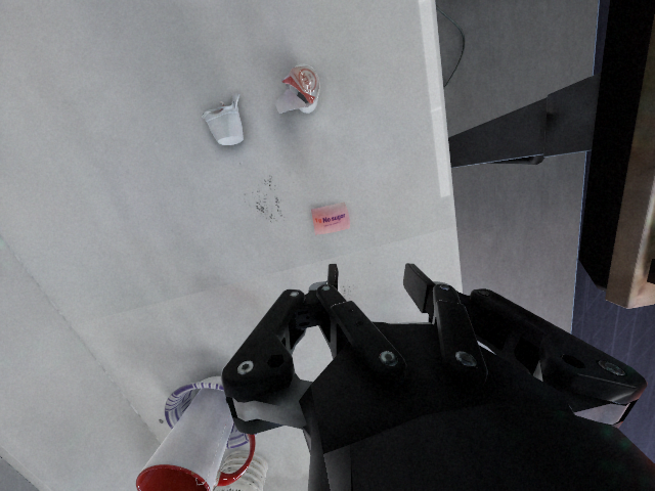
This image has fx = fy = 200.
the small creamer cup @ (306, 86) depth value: 18.9 cm.
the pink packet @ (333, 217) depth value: 25.3 cm.
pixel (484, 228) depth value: 112.6 cm.
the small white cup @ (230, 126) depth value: 20.9 cm.
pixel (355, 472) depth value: 3.7 cm.
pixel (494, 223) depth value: 111.7 cm.
